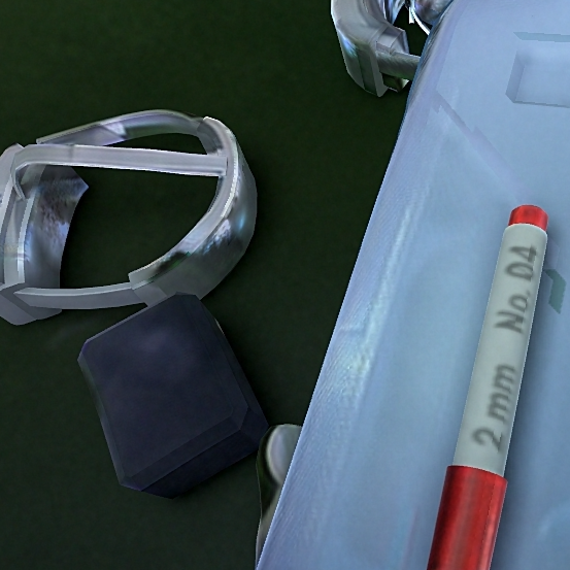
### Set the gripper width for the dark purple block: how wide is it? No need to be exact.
13cm

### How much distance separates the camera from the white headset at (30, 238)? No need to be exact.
67cm

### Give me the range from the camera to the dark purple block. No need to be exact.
55cm

